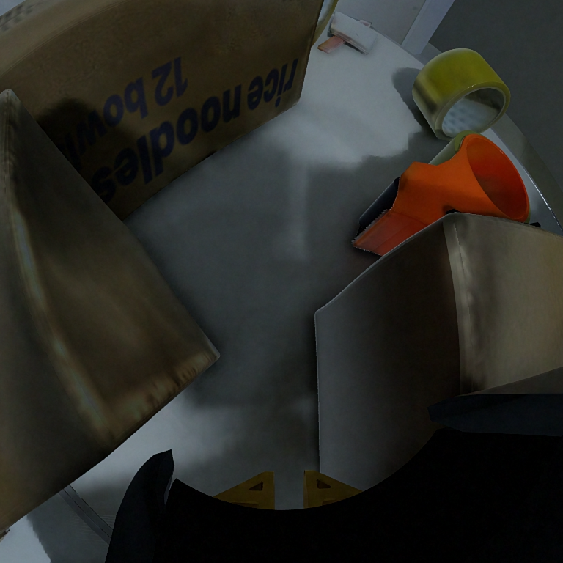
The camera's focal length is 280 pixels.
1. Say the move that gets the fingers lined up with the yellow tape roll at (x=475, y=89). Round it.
6 inches to the right / 8 inches up
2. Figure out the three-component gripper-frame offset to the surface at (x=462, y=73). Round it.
6 inches to the right / 9 inches up / 5 inches forward
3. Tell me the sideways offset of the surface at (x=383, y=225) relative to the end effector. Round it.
2 inches to the right
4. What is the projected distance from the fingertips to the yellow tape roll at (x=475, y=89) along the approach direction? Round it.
5 inches
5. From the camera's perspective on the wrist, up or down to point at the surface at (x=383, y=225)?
Up
